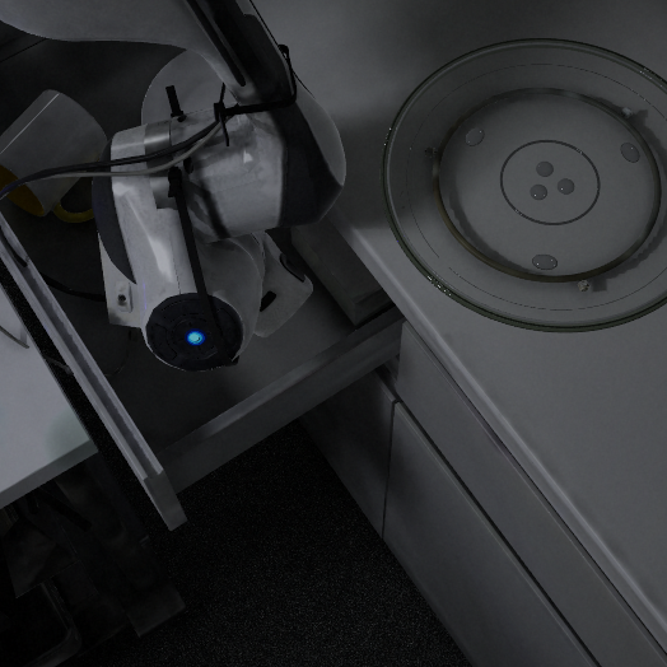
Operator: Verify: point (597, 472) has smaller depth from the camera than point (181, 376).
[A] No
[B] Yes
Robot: [B] Yes
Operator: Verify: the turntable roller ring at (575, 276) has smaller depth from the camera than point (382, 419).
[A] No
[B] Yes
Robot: [B] Yes
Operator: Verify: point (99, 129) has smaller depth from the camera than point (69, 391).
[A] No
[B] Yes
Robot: [B] Yes
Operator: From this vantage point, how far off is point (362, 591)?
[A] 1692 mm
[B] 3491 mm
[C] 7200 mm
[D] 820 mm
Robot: [A] 1692 mm
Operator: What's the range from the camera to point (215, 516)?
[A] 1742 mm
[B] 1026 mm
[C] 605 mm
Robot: [A] 1742 mm
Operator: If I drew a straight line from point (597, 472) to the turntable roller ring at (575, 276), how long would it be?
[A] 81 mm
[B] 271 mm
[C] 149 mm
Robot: [C] 149 mm
